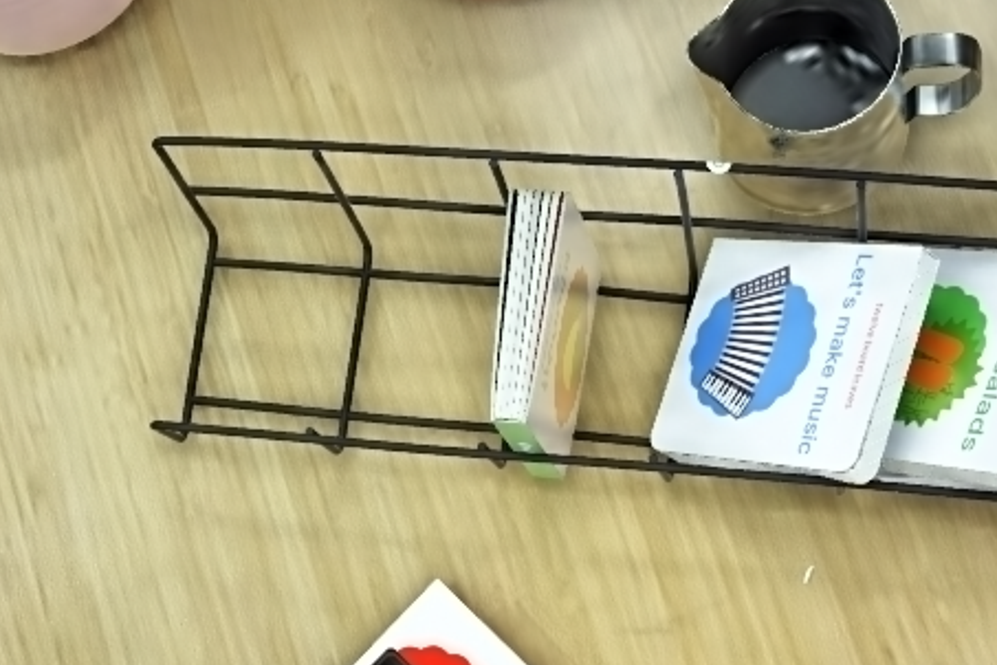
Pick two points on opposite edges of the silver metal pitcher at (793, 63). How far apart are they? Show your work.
Real size: about 11.2 cm
Opposite edges: (686, 57), (981, 76)
Apparent size = sqrt((981 - 686)^2 + (76 - 57)^2) = 296 px
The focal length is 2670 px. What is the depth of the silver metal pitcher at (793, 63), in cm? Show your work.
Distance from the camera = focal length * real size / apparent size = 2670 * 11.2 / 296 = 101.0 cm
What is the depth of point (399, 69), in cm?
110.9
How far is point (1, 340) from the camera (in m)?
1.12
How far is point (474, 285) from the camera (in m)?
1.08
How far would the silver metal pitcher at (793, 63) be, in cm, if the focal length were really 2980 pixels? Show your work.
Distance from the camera = focal length * real size / apparent size = 2980 * 11.2 / 296 = 112.8 cm
